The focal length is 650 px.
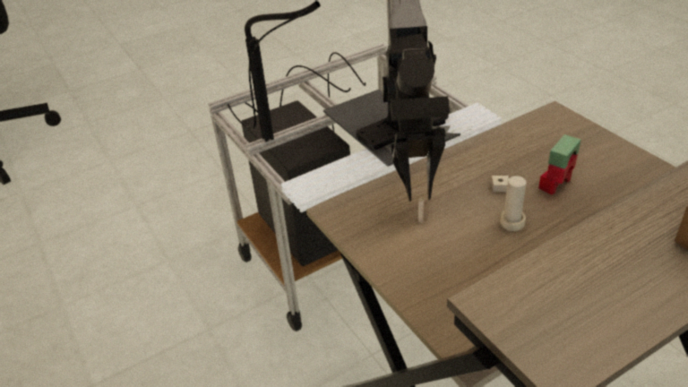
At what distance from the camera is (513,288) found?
84.1 centimetres

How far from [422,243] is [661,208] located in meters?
0.37

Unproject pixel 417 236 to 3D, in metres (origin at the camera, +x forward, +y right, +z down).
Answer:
(1.117, 0.127, 0.075)

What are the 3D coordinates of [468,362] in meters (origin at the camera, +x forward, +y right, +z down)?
(0.803, 0.155, 0.209)

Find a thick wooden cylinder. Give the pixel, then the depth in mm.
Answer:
[515,198], 1076 mm

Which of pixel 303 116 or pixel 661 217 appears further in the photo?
pixel 303 116

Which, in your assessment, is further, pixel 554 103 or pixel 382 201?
pixel 554 103

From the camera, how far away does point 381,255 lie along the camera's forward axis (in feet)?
3.57

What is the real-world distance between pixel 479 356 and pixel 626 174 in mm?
612

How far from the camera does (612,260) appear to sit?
0.87 m

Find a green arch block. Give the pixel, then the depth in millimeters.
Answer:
(562, 153), 1128 millimeters

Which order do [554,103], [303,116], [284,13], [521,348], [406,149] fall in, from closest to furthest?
[521,348], [406,149], [284,13], [554,103], [303,116]

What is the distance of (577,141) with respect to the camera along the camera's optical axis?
1152mm

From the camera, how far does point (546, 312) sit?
0.81 metres

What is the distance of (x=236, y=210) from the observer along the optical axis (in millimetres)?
1726

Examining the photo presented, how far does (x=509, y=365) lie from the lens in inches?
30.00

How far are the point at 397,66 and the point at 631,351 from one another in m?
0.57

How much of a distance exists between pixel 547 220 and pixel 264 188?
0.73 m

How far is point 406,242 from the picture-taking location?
1.11 metres
